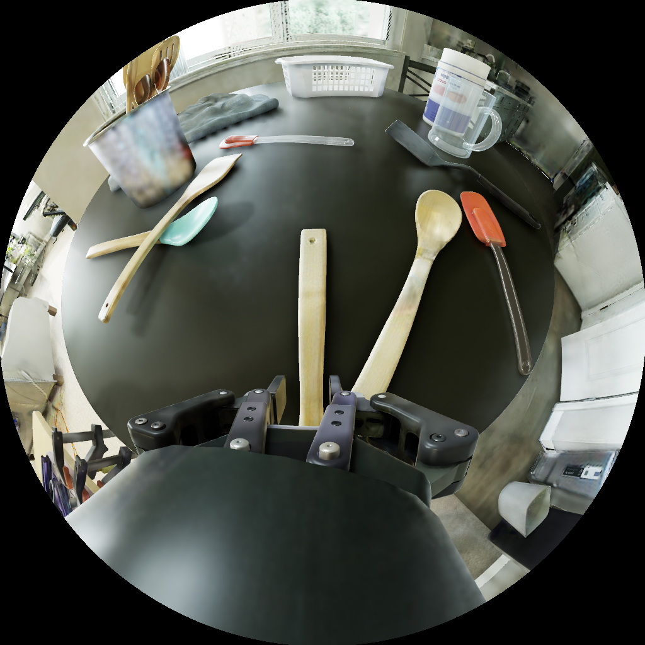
**Question:** does the camera sit more than 27 inches from the white plastic basket seen at 297,82
(A) No (B) Yes
**Answer:** (A) No

**Question:** What distance separates the wooden spoon seen at 375,374 from the camera?
(A) 6.7 inches (B) 3.7 inches
**Answer:** (A) 6.7 inches

**Question:** Along the viewing direction, how far away is the silver holder seen at 138,158?
(A) 6.3 inches (B) 9.8 inches
**Answer:** (A) 6.3 inches

**Question:** Need the closer of the wooden fork seen at 309,390 and the spot at pixel 282,470 to the camera.
(A) the wooden fork seen at 309,390 (B) the spot at pixel 282,470
**Answer:** (B) the spot at pixel 282,470

